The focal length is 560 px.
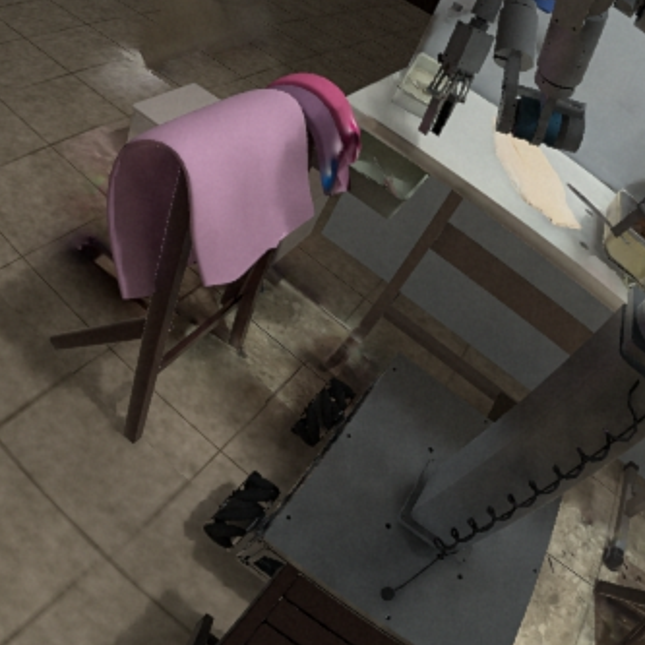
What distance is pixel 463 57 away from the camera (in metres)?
0.900

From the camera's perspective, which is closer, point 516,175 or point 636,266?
point 636,266

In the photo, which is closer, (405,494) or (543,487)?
(543,487)

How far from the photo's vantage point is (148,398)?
1.127 metres

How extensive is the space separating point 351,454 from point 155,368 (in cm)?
42.1

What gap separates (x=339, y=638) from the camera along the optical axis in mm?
742

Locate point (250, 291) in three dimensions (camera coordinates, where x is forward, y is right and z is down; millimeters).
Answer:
(1383, -178, -77)

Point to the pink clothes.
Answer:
[235, 134]

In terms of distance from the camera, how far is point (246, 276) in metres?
1.325

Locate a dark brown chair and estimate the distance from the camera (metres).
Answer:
(138, 405), 1.135 metres

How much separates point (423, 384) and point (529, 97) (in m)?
0.714

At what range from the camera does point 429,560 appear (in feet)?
3.352

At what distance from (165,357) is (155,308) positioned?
0.305m

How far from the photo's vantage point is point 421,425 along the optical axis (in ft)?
4.016

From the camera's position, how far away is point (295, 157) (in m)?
0.855

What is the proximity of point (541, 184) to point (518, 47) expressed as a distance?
484mm

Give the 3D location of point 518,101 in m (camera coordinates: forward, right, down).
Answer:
(0.790, 0.315, -0.329)

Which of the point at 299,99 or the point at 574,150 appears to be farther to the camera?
the point at 299,99

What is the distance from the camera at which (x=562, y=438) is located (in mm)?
781
